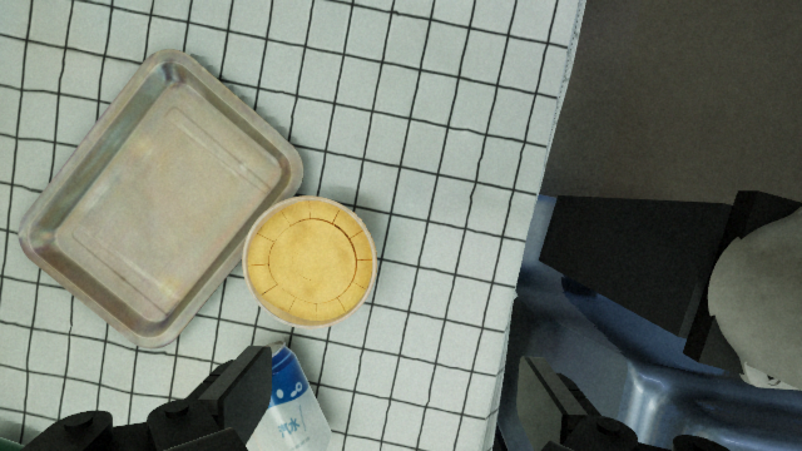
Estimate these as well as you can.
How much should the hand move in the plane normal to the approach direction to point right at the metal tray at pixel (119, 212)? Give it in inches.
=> 11 inches to the left and 1 inch up to line up with the metal tray.
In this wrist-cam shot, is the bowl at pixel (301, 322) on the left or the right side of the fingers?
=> Left, that's it.
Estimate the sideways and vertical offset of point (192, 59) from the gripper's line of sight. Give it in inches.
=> Slide 8 inches to the left and 7 inches up.
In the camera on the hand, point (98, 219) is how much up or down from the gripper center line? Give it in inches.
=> 1 inch up in the tool frame.
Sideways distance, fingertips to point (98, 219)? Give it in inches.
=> 12 inches to the left or so.
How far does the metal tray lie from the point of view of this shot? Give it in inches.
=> Close to 16 inches.
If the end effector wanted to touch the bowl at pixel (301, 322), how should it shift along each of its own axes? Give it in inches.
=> In the end effector's frame, the offset from the fingertips to the bowl at pixel (301, 322) is 3 inches to the left, 2 inches down and 8 inches forward.
